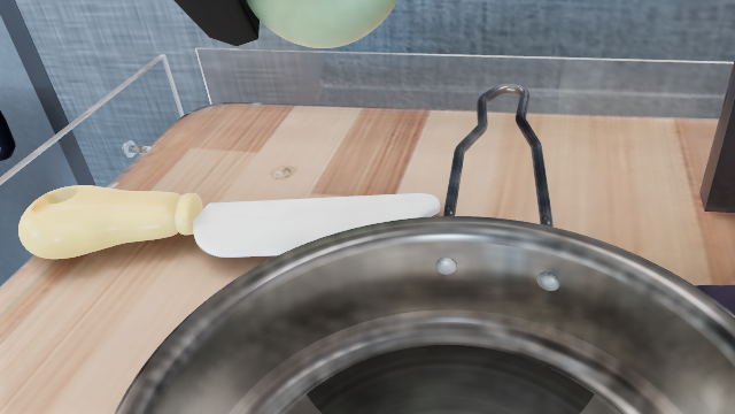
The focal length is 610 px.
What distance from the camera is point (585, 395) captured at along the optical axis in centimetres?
11.9

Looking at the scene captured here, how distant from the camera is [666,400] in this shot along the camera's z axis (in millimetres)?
110

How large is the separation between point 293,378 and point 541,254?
0.187 ft

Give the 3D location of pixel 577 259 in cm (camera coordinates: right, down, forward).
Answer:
(4.0, 1.0, 11.5)

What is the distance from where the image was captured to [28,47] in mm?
348

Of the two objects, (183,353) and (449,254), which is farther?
(449,254)

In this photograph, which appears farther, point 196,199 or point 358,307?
point 196,199

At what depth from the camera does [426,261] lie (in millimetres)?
128

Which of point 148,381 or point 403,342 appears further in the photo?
point 403,342

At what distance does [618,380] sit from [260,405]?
0.071m

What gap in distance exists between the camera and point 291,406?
0.123m

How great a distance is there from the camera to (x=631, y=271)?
108 mm

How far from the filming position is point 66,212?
0.605 ft

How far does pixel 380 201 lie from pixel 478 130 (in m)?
0.055

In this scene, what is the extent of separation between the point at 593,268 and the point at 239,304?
0.217ft

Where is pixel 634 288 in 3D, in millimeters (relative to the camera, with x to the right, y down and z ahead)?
(47, 14, 108)

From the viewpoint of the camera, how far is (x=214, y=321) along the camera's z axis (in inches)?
4.29
